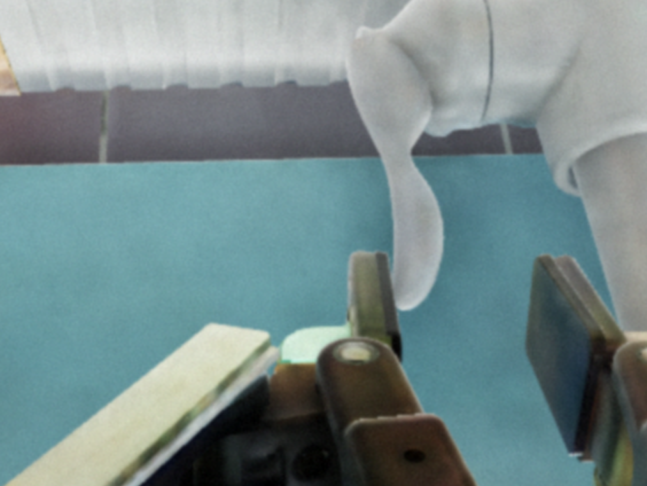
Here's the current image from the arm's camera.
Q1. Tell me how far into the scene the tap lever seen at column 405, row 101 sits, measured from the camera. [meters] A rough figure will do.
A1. It's roughly 0.20 metres from the lens.

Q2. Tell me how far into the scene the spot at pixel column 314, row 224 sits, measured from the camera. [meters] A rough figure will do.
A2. It's roughly 0.23 metres from the lens.

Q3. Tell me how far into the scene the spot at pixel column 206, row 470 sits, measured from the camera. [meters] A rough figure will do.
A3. It's roughly 0.12 metres from the lens.

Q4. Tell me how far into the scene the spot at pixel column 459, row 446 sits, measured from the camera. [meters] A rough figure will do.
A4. It's roughly 0.20 metres from the lens.

